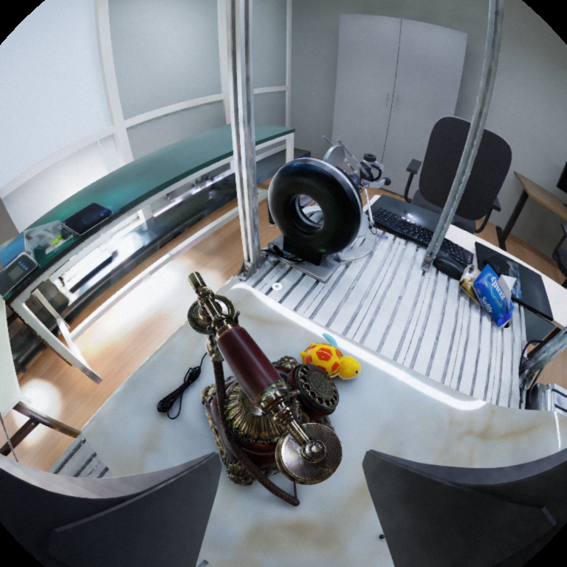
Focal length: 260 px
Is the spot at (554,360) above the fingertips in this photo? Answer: Yes
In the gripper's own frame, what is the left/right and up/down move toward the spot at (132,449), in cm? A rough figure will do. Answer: Left: 28 cm, then down: 28 cm
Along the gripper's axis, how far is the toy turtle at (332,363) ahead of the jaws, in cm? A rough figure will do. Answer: Around 30 cm
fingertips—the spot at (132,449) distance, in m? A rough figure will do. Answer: Around 0.43 m
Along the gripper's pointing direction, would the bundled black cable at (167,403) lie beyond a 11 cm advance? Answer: Yes
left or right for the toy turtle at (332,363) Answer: Right
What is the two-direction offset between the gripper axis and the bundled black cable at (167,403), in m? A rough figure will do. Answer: Left: 0.21 m, then down: 0.21 m
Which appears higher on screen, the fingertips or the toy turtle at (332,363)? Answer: The toy turtle at (332,363)
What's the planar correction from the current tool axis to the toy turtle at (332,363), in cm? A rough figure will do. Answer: Right: 8 cm, then down: 15 cm
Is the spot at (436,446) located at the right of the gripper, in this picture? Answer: Yes
